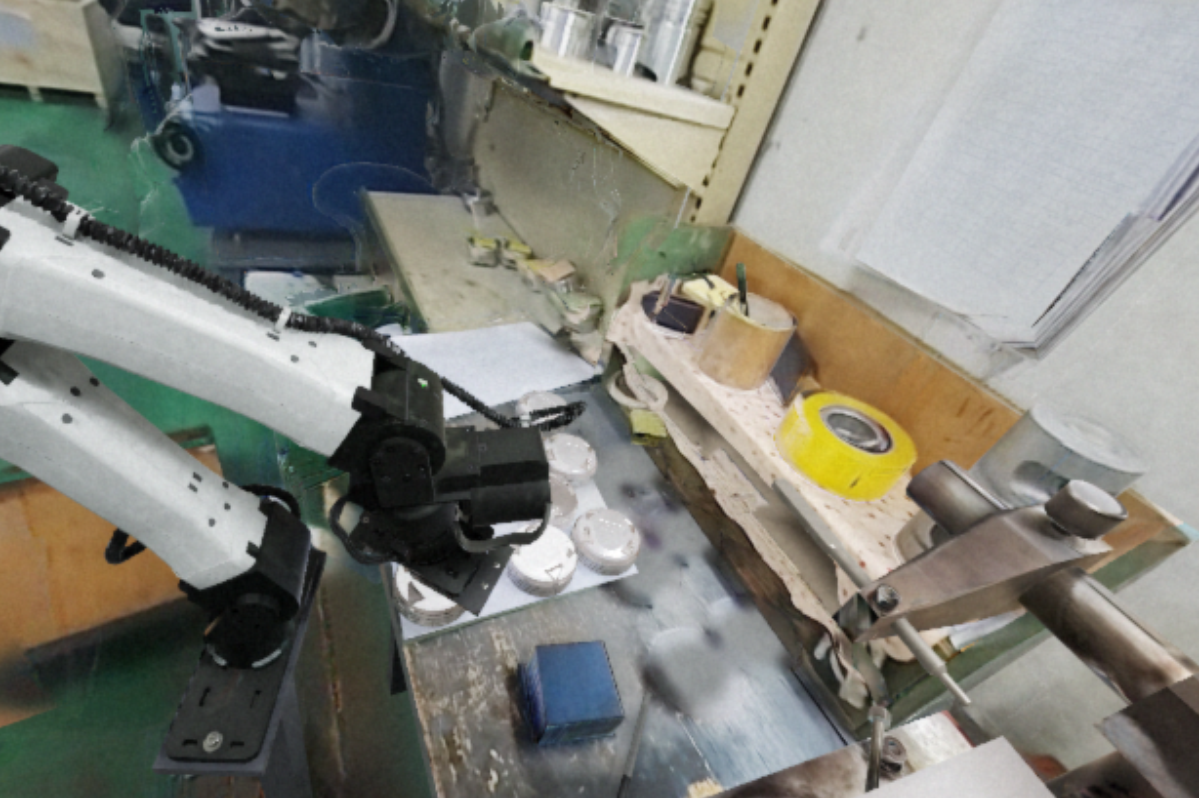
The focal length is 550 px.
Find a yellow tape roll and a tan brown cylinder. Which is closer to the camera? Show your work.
Yellow tape roll: pixel (832, 457), depth ≈ 56.8 cm
Tan brown cylinder: pixel (752, 342), depth ≈ 66.8 cm
Compare the depths: 56.8 < 66.8
Closer to the camera: yellow tape roll
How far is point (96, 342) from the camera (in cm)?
27.0
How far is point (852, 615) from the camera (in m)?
0.204
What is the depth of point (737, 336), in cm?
67.5
